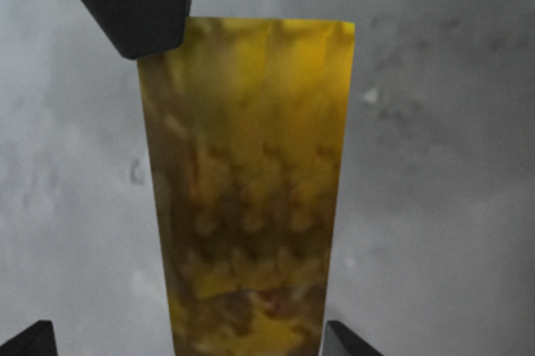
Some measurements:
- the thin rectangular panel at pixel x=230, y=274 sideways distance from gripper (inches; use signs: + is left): -0.4
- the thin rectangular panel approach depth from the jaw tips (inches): 0.8
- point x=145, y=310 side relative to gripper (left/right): left
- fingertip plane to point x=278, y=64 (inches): 1.4
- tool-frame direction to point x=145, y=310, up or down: down
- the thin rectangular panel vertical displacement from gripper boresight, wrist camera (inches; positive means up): 0.2
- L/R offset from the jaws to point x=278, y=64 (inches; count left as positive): -0.8
